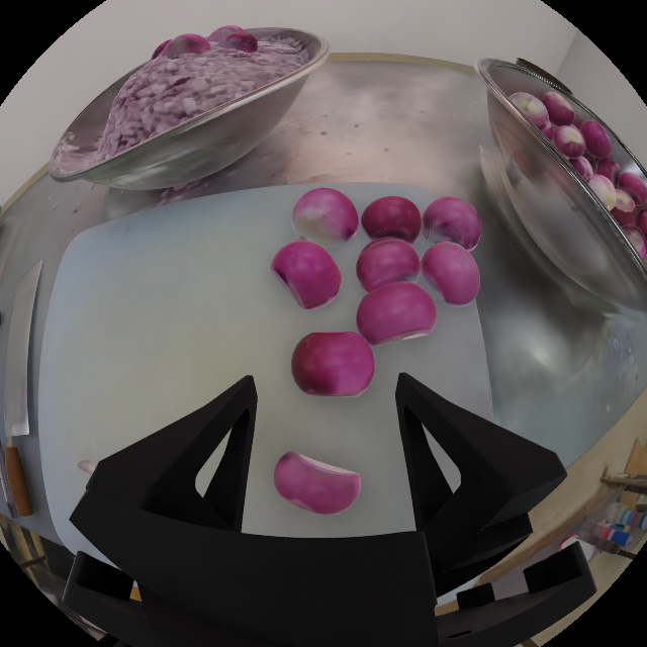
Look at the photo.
dist the onion located at (349, 357) to the steel cleaver located at (24, 306) = 43 cm
dist pixel (375, 377) to pixel (373, 517) = 9 cm
dist pixel (189, 432) to pixel (195, 390) = 11 cm
dist pixel (128, 217) to pixel (500, 136) = 35 cm
lens-to-steel cleaver located at (24, 306) distance = 20 cm
pixel (195, 390) depth = 16 cm
